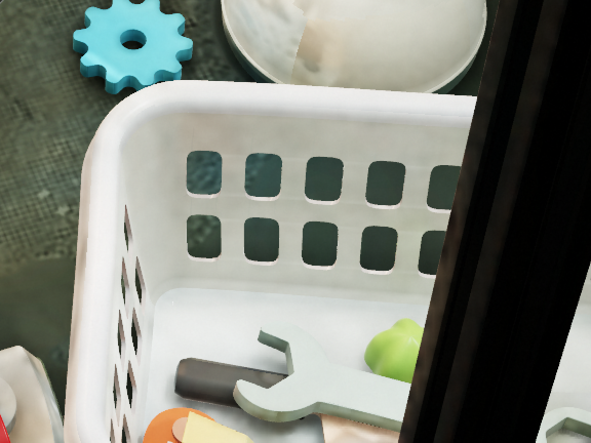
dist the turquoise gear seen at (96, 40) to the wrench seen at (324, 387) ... 221 millimeters.
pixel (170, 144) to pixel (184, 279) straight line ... 83 millimeters.
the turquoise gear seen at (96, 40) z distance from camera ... 1279 millimeters.
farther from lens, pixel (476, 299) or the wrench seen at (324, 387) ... The wrench seen at (324, 387).
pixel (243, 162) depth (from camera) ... 1150 millimeters.
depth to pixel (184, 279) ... 1201 millimeters.
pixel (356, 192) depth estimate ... 1161 millimeters.
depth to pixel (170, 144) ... 1141 millimeters.
